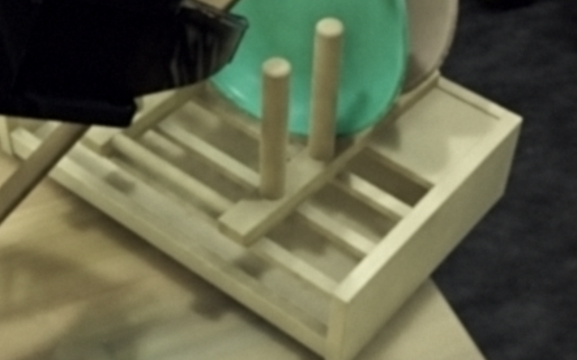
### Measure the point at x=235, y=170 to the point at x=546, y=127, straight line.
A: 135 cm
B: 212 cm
A

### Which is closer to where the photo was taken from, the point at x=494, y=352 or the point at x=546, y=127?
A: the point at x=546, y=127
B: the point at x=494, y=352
B

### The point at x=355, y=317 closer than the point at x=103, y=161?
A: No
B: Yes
B

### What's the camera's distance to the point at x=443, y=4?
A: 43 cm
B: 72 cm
A

